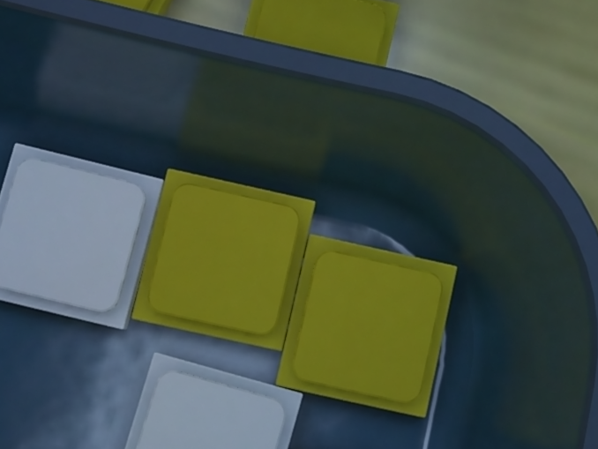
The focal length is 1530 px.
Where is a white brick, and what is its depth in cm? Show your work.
Location: (51, 251)
Opposite edges: (49, 312), (87, 160)
Size in pixels = √((87 - 49)² + (312 - 160)²) = 157 px
True size ≈ 3.1 cm
Distance from the camera = focal length × true size / size in pixels = 1530 × 3.1 / 157 = 30.2 cm
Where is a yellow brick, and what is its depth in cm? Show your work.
Location: (201, 252)
Opposite edges: (206, 335), (240, 184)
Size in pixels = √((240 - 206)² + (335 - 184)²) = 155 px
True size ≈ 3.1 cm
Distance from the camera = focal length × true size / size in pixels = 1530 × 3.1 / 155 = 30.6 cm
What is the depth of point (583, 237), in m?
0.276
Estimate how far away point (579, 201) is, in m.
0.277
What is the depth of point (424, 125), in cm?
28.7
